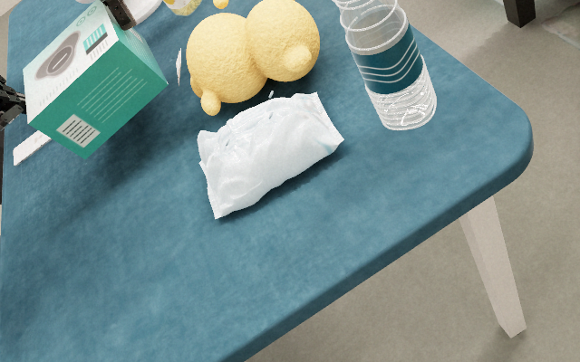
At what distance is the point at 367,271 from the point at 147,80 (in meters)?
0.405

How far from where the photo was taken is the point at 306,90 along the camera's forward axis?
0.664 metres

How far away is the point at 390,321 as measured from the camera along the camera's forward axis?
1.181m

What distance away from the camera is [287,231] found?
1.798ft

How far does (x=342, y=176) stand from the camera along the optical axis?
556 mm

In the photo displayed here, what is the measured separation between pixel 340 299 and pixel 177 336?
31.07 inches

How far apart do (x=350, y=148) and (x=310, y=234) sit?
11.6cm

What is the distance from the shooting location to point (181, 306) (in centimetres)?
55.8

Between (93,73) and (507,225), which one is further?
(507,225)

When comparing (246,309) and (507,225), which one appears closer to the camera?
(246,309)

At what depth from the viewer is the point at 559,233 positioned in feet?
3.666

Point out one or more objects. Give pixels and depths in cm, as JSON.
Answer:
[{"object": "teal box", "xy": [98, 56], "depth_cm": 63.1}, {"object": "yellow plush toy", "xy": [255, 49], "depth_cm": 61.9}, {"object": "white tissue pack", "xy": [261, 159], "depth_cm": 55.2}, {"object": "clear water bottle", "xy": [406, 71], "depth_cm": 48.1}, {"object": "id card", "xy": [26, 146], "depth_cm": 92.8}]

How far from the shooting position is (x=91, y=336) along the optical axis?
0.595 metres

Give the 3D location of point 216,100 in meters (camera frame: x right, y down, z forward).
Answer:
(-0.099, -0.107, 0.649)

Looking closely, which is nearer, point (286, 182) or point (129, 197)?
point (286, 182)

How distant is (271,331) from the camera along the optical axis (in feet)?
1.634

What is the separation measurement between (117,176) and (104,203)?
0.048 metres

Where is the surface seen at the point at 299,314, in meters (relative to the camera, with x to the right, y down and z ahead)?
(0.010, 0.137, 0.497)
